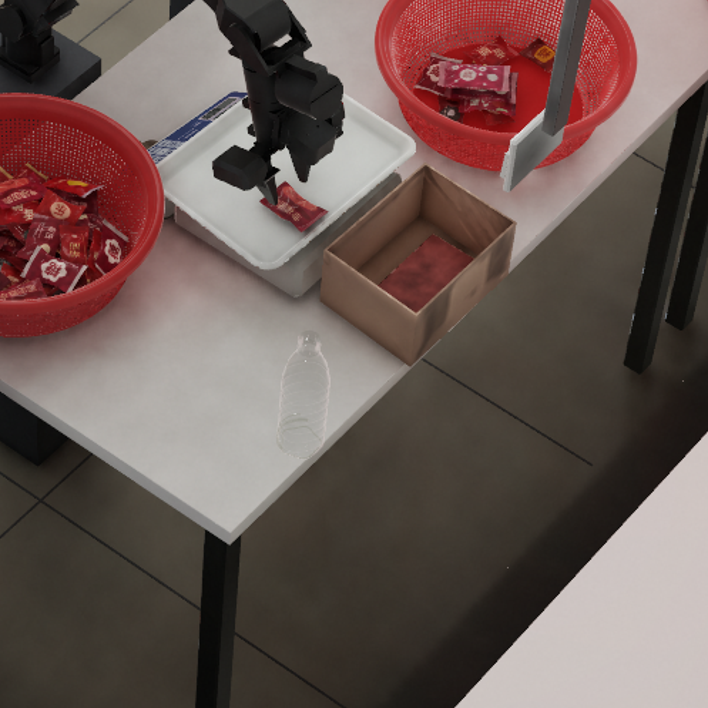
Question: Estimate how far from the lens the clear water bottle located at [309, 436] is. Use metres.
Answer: ~3.62 meters

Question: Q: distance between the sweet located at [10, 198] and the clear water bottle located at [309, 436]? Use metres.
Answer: ~0.53 meters

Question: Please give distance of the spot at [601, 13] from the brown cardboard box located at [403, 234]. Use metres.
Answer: ~0.43 meters

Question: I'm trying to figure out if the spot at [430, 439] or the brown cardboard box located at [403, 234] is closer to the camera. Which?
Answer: the brown cardboard box located at [403, 234]

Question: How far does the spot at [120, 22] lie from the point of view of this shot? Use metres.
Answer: ~5.22 meters

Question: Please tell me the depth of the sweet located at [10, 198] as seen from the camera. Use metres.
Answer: ~3.84 meters

